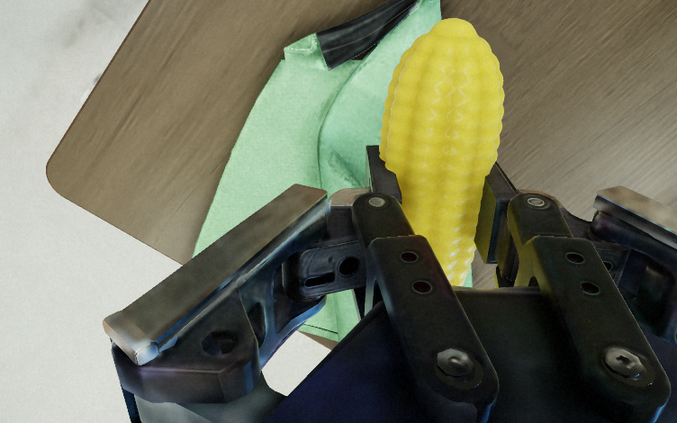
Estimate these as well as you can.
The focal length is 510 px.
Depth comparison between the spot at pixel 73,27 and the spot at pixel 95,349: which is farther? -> The spot at pixel 95,349
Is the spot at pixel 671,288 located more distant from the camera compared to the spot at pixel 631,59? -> Nope
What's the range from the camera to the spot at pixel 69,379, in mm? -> 1374 mm
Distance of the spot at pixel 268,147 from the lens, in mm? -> 275 mm
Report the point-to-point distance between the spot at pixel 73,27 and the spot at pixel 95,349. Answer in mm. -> 813 mm
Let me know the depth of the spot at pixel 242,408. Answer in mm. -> 82 mm
